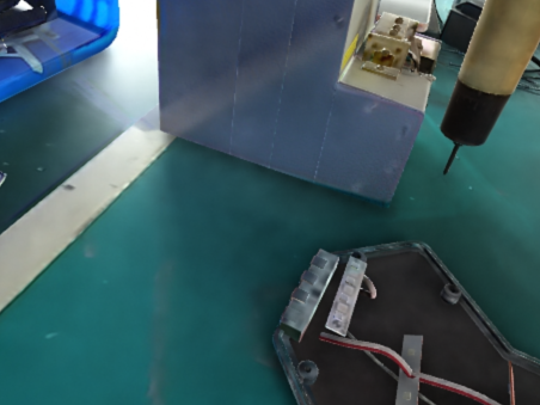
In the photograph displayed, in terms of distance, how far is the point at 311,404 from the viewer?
0.215 meters

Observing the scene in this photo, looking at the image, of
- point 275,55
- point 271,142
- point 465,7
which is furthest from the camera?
point 465,7

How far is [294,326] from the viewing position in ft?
0.763

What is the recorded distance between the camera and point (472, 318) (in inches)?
10.32

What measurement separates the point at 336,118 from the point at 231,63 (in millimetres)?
78

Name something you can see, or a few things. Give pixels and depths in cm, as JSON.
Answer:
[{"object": "pale stepped machine", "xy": [313, 92], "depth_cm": 29.0}, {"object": "light strip", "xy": [407, 404], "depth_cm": 21.0}]

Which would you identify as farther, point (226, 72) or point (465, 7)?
point (465, 7)

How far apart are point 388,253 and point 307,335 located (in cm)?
8.1

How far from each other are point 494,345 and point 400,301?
5.1 centimetres

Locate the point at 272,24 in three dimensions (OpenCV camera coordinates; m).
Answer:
(0.002, -0.107, 0.272)

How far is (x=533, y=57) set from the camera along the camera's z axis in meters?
0.534

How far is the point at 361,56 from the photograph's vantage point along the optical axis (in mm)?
315

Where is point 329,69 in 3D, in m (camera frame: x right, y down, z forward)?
(0.036, -0.081, 0.277)

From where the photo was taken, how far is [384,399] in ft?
0.736

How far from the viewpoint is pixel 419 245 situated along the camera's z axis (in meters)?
0.297

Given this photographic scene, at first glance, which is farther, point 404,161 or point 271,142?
point 271,142

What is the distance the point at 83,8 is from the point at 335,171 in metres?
0.327

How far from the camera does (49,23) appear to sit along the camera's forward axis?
1.487 ft
